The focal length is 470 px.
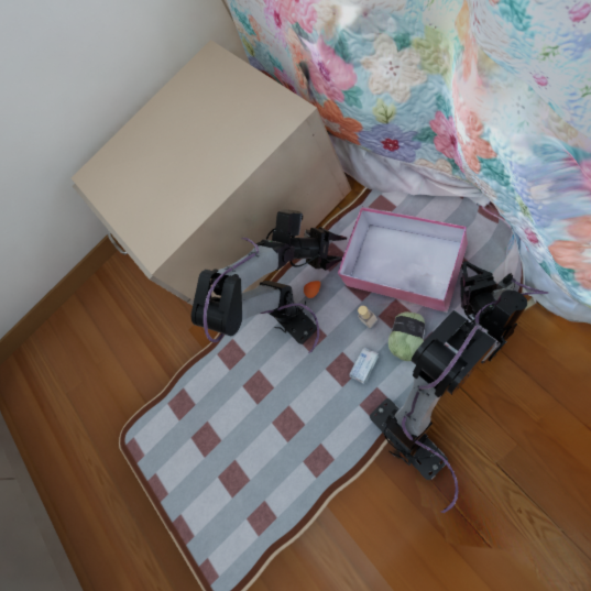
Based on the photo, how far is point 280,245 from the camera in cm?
115.9

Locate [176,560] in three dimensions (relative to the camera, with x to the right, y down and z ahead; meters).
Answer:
(-0.314, 0.699, 1.280)

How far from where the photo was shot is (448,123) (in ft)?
3.615

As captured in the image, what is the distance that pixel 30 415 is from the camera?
1.587 metres

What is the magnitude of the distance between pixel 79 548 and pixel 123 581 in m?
0.175

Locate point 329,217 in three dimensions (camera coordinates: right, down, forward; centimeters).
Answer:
(10.6, -24.3, 146.1)

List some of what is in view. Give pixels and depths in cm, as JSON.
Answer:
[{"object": "white tissue pack", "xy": [365, 360], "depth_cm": 125.4}, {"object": "green yarn ball", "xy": [406, 348], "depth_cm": 118.8}, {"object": "pink box", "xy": [392, 259], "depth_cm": 133.8}]

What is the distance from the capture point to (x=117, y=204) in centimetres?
123.5

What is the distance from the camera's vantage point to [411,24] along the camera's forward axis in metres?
0.962

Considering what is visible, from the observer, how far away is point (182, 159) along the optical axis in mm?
1214

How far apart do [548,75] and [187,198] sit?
79.8 cm

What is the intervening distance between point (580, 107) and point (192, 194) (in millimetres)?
825

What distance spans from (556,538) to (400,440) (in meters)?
0.381

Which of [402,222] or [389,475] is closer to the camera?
[389,475]

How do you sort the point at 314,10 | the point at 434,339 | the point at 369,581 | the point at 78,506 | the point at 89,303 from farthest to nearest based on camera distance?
the point at 89,303 > the point at 78,506 > the point at 369,581 > the point at 314,10 > the point at 434,339

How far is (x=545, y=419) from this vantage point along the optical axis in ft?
3.627

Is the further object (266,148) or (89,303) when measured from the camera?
(89,303)

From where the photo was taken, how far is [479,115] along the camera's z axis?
33.90 inches
